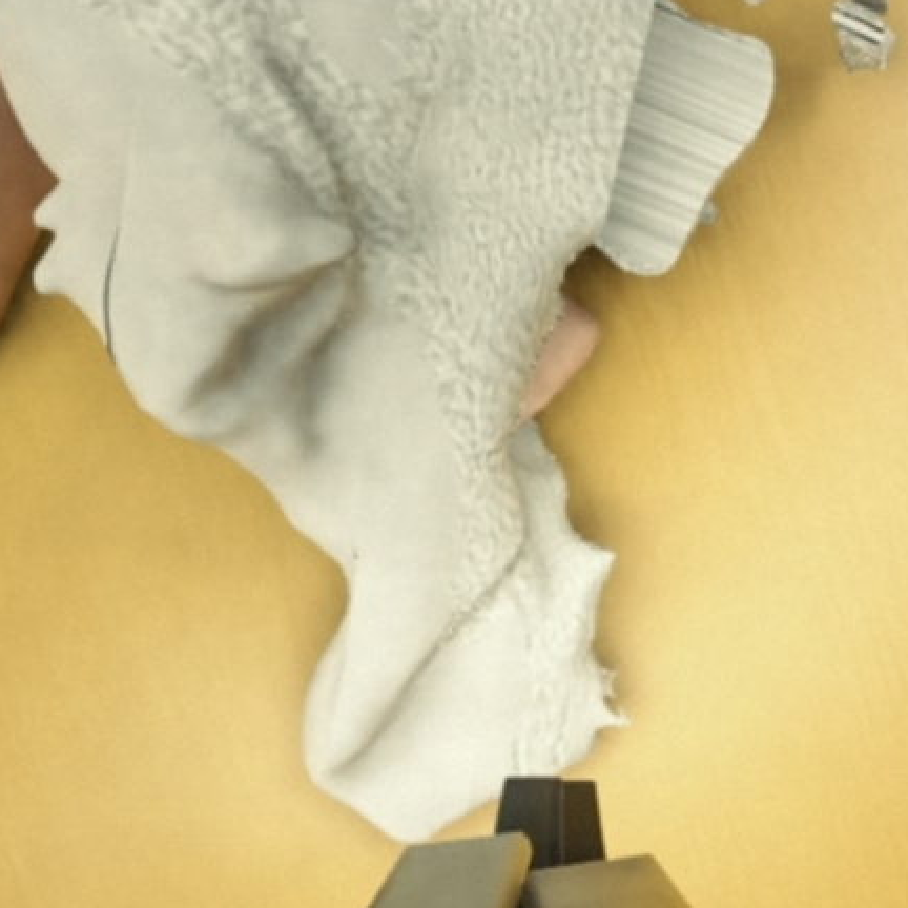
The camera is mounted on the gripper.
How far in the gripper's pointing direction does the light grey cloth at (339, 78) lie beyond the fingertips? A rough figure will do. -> Estimated 9 cm.
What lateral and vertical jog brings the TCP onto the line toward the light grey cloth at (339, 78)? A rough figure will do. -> That's 4 cm left and 12 cm up.
